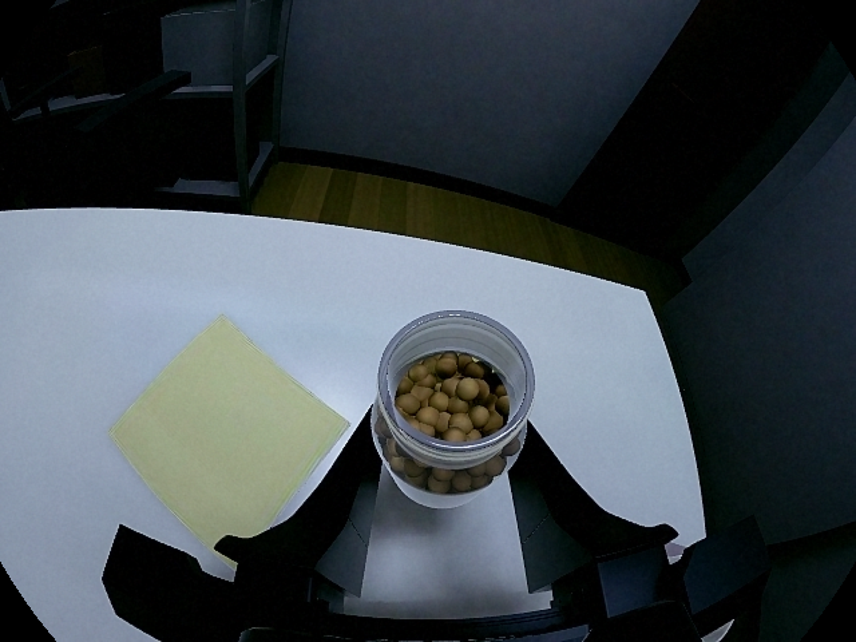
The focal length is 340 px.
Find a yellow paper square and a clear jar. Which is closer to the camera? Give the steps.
Yellow paper square: pixel (253, 454), depth ≈ 17.0 cm
Clear jar: pixel (431, 468), depth ≈ 8.0 cm
Depths: 8.0 < 17.0
Closer: clear jar
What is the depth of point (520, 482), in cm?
10.4
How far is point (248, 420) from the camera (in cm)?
17.9
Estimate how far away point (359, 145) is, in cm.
134.1
